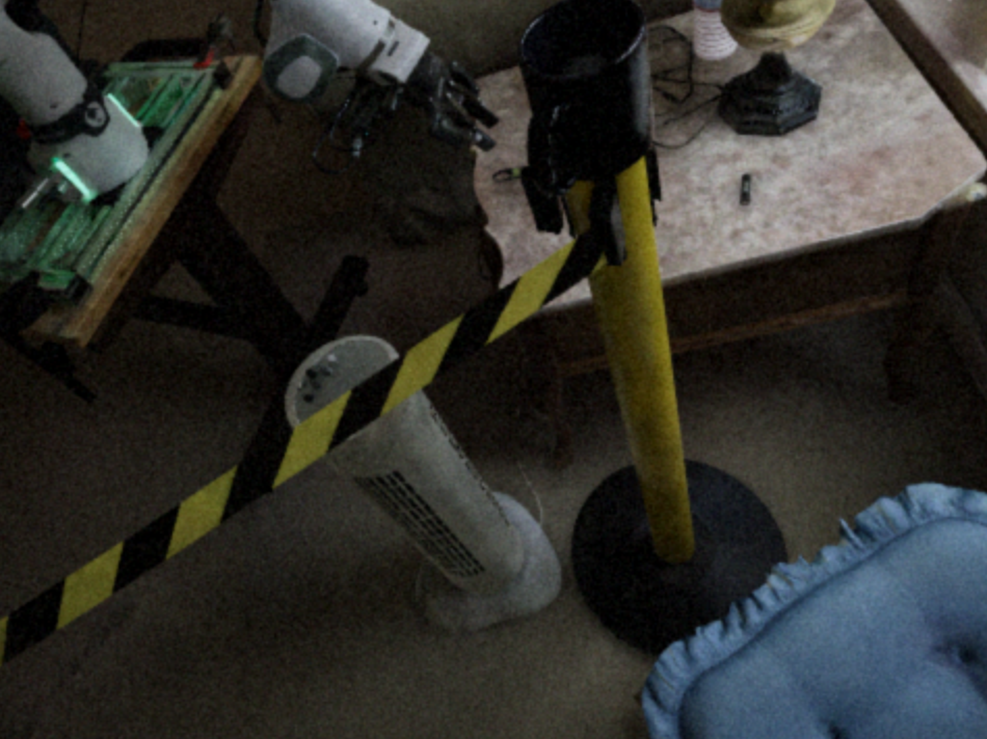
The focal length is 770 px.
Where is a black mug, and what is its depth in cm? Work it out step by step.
Location: (557, 59)
Opposite edges: (528, 98), (651, 87)
Size in pixels = √((651 − 528)² + (98 − 87)²) = 123 px
Physical size ≈ 8.0 cm
Distance from the camera = focal length × physical size / size in pixels = 770 × 8.0 / 123 = 50.1 cm
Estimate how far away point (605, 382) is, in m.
1.579
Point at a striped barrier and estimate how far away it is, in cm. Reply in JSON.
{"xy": [32, 619], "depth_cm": 56.8}
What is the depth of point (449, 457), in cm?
100.5
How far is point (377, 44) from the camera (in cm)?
96.8
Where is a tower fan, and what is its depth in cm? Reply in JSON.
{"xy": [441, 507], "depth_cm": 103.8}
